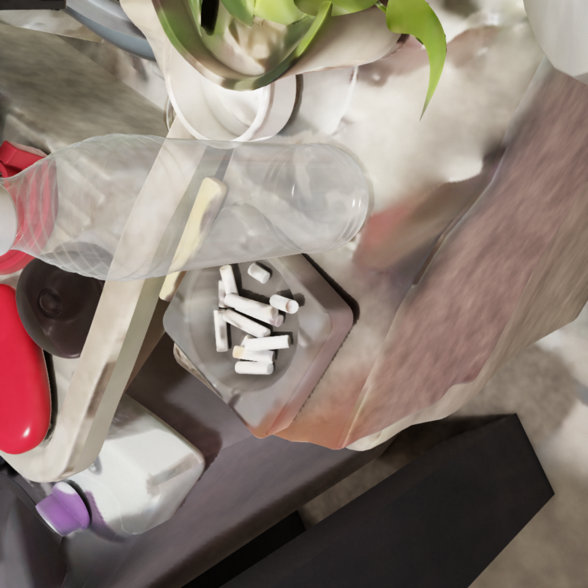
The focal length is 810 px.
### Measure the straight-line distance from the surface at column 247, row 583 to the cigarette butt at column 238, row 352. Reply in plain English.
17.9 inches

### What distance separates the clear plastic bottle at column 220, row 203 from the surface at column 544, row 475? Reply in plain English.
Approximately 43.5 inches.

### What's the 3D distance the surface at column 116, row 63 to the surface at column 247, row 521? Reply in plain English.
About 22.5 inches.

